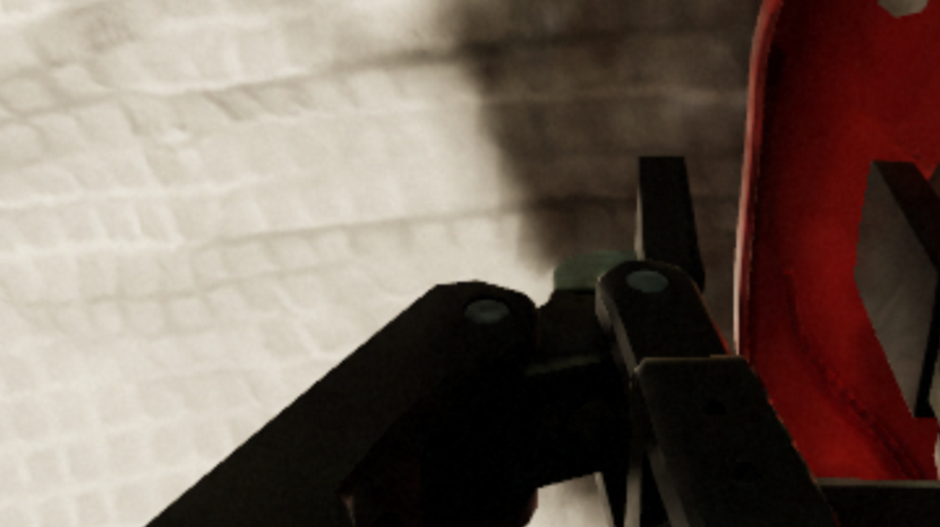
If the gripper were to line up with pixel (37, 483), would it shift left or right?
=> left
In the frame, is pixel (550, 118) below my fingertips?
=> no
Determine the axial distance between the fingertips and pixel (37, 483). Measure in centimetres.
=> 8.9 centimetres
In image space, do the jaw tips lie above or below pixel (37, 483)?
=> above
